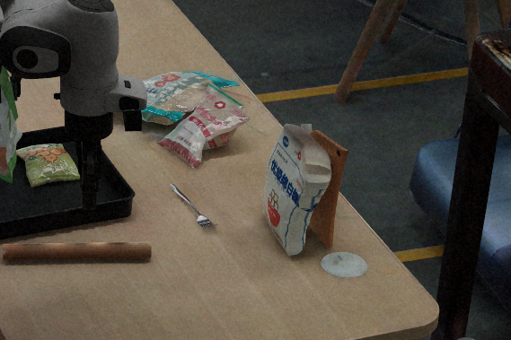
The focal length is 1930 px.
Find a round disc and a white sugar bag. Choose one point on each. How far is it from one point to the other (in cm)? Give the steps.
Round disc: pixel (356, 266), depth ≈ 320.5 cm
White sugar bag: pixel (300, 170), depth ≈ 317.8 cm
Gap across the image ≈ 18.6 cm
Depth gap = 320.5 − 317.8 = 2.7 cm
Total distance = √(gap across the image² + depth gap²) = √(18.6² + 2.7²) = 18.8 cm
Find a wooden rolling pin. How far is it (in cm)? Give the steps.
Location: (9, 252)
Opposite edges: (2, 251), (151, 250)
Span in the image = √((151 − 2)² + (251 − 250)²) = 149 px
Real span ≈ 24.6 cm
Distance from the camera = focal length × real span ÷ span in the image = 1930 × 24.6 ÷ 149 = 318.6 cm
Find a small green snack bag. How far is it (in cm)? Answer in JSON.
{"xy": [48, 165], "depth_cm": 340.6}
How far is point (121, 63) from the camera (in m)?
3.795
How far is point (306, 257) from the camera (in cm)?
323.0
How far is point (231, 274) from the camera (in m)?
3.185
